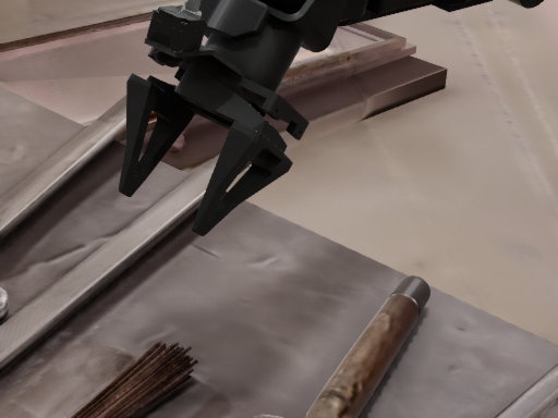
[request] Using depth, how far is the hammer near (x=376, y=357) from the long metal bar near (x=141, y=235)?
[reply] About 10.7 inches
[request] In terms of depth, which comes first from the camera: the hammer near (x=376, y=357) or the long metal bar near (x=141, y=235)?
[reply] The hammer
[request] Please identify which of the spot at pixel (x=132, y=404) and the spot at pixel (x=100, y=139) is nearest the camera.
[reply] The spot at pixel (x=132, y=404)
[request] closer to camera: the spot at pixel (x=440, y=377) or the spot at pixel (x=105, y=235)?
[reply] The spot at pixel (x=440, y=377)
